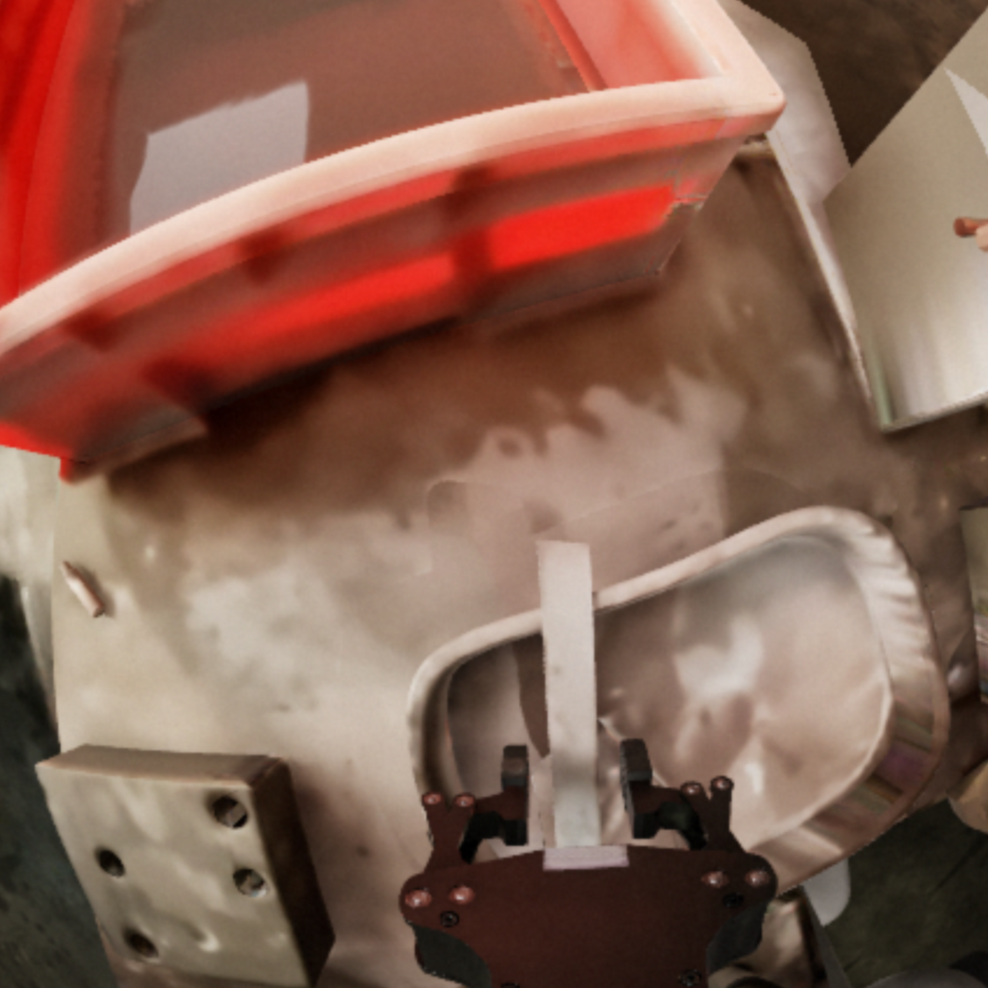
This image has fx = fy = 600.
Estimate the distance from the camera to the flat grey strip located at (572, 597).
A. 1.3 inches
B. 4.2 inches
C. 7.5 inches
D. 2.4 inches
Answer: C.
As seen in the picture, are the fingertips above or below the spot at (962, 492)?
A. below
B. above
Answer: A.
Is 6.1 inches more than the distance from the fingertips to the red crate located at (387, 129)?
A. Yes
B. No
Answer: B.
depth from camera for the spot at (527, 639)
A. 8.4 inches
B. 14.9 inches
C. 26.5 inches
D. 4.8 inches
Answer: A.
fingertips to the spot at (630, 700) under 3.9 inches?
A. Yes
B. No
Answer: A.
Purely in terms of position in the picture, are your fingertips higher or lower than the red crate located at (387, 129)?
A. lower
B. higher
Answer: A.
